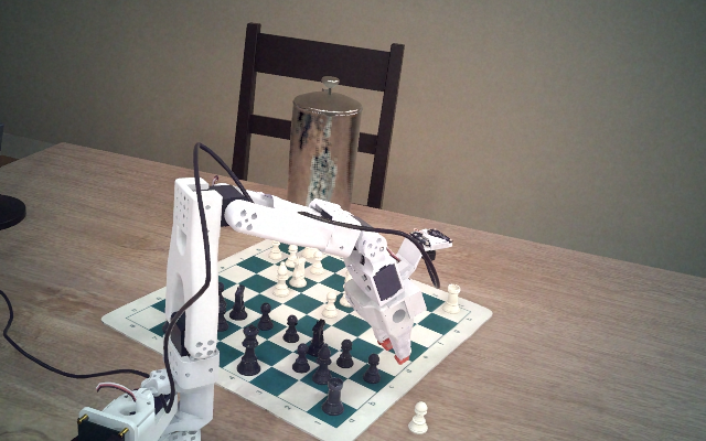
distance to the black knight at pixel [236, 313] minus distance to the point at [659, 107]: -150.8 cm
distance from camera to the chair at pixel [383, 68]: 193.9 cm
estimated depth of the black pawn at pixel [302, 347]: 84.1 cm
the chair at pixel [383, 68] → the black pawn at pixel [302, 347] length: 122.1 cm
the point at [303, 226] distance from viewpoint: 65.2 cm
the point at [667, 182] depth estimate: 251.6 cm
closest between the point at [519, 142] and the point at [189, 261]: the point at [189, 261]
